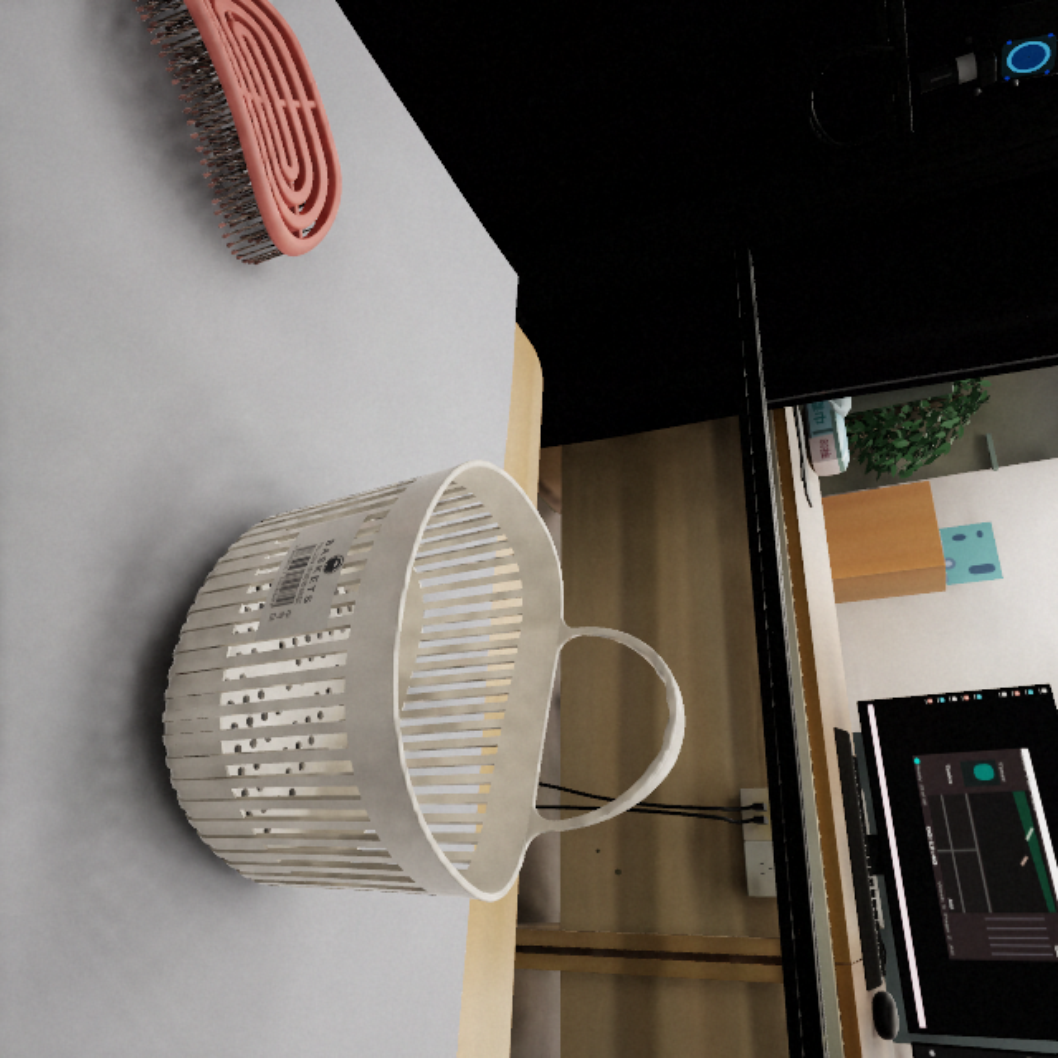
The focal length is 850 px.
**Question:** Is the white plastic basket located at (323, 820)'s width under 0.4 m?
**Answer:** Yes.

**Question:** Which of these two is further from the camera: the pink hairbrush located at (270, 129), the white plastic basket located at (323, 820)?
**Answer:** The pink hairbrush.

